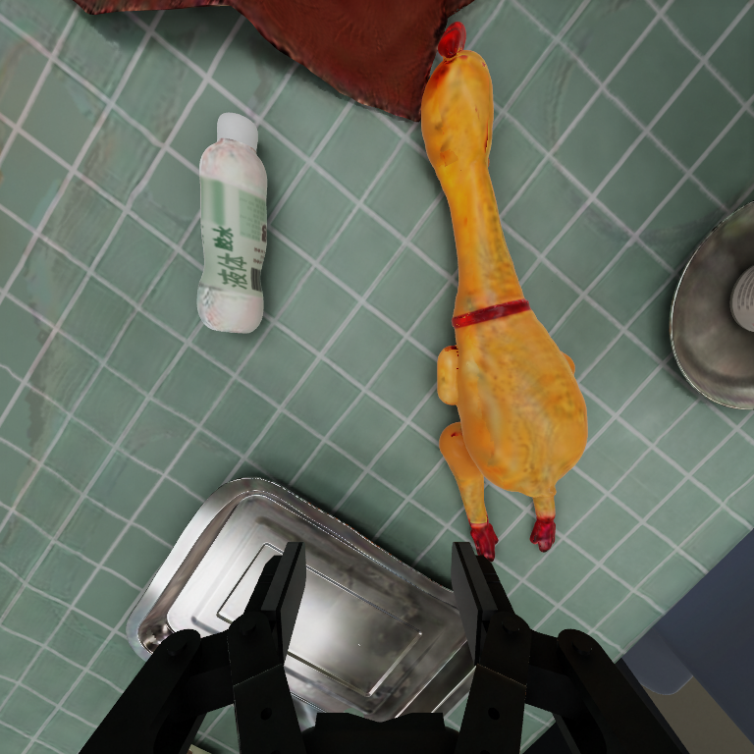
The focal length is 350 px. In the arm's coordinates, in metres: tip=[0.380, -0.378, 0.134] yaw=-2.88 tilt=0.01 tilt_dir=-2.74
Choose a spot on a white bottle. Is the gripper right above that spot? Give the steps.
White bottle: at (244, 200)
Spot straight below the gripper: (376, 458)
Offset right in the picture: about -0.074 m
Offset up in the picture: about 0.167 m
Picture right, in the arm's axes = (cos(yaw), sin(yaw)) = (cos(-2.88), sin(-2.88)) = (-0.966, -0.259)
Picture up, in the arm's axes = (-sin(yaw), cos(yaw)) = (0.259, -0.966)
Move = offset right * picture right + offset up * picture up = -0.074 * (-0.966, -0.259) + 0.167 * (0.259, -0.966) = (0.115, -0.142) m
Goal = tip + move = (0.380, -0.378) + (0.115, -0.142) = (0.495, -0.520) m
Length of the move = sqrt(0.115^2 + (-0.142)^2) = 0.183 m
Lined up (within 0.02 m)? 0.183 >= 0.02, so no
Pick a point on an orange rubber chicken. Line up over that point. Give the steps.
Orange rubber chicken: at (542, 438)
Spot straight below the gripper: (376, 458)
Offset right in the picture: about 0.086 m
Offset up in the picture: about 0.042 m
Picture right, in the arm's axes = (cos(yaw), sin(yaw)) = (cos(-2.88), sin(-2.88)) = (-0.966, -0.259)
Picture up, in the arm's axes = (-sin(yaw), cos(yaw)) = (0.259, -0.966)
Move = offset right * picture right + offset up * picture up = 0.086 * (-0.966, -0.259) + 0.042 * (0.259, -0.966) = (-0.072, -0.063) m
Goal = tip + move = (0.380, -0.378) + (-0.072, -0.063) = (0.308, -0.441) m
Length of the move = sqrt((-0.072)^2 + (-0.063)^2) = 0.096 m
Lined up already (within 0.02 m)? 0.096 >= 0.02, so no
